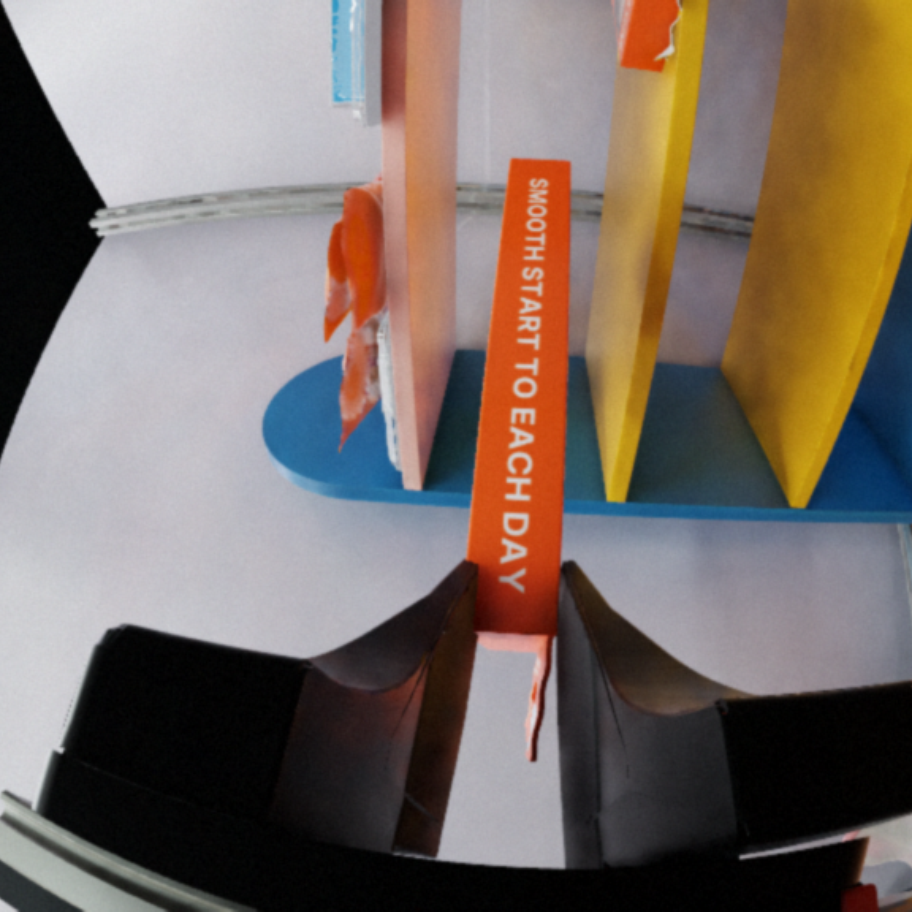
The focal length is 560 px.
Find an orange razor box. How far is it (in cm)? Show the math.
Location: (509, 482)
Opposite edges: (476, 457), (565, 461)
Apparent size = √((565 - 476)² + (461 - 457)²) = 89 px
Real size ≈ 2.3 cm
Distance = focal length · real size / apparent size = 560 · 2.3 / 89 = 14.5 cm
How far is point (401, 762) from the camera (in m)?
0.063
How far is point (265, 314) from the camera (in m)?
0.531
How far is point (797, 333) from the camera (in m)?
0.354
